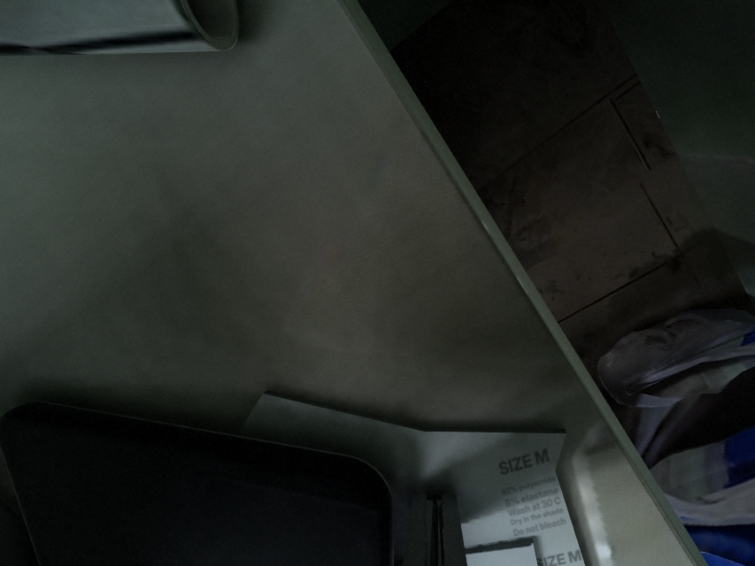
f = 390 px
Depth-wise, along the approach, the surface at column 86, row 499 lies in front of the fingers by 13 millimetres.
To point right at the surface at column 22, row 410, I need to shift 146 millimetres to the left and 26 millimetres up.
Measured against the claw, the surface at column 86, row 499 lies left.
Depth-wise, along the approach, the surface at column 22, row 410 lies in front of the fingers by 20 millimetres.
